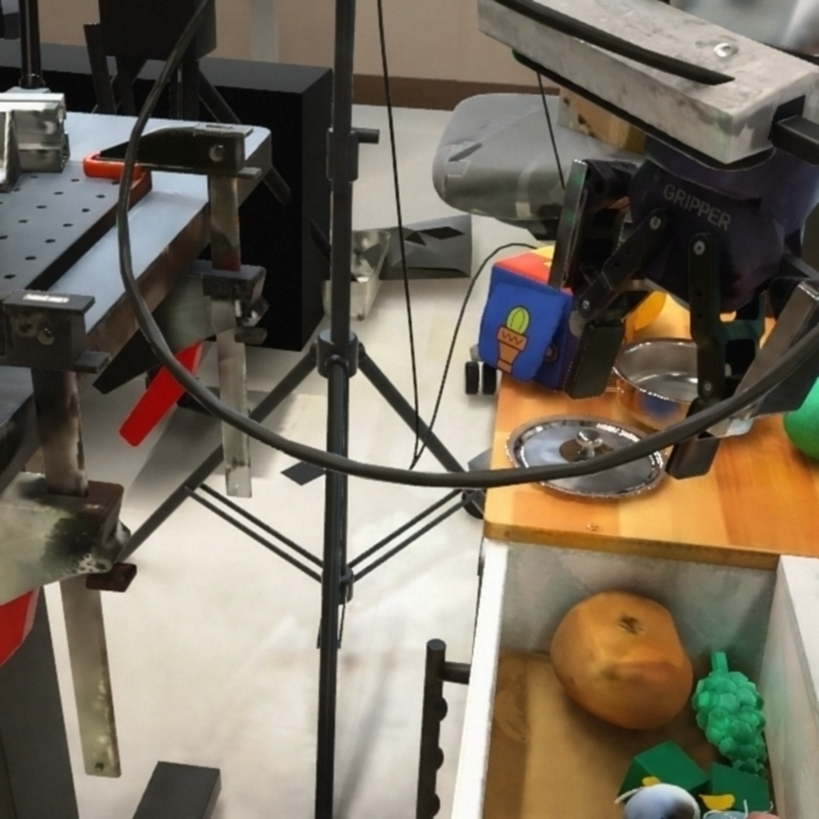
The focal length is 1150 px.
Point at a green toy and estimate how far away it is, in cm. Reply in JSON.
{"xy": [724, 708], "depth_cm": 63.0}
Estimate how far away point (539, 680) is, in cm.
67.2
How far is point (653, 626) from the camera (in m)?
0.636
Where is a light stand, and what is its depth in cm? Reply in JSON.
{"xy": [328, 355], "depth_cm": 123.1}
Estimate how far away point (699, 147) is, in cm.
35.1
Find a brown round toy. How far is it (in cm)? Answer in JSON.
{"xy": [627, 662], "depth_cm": 61.1}
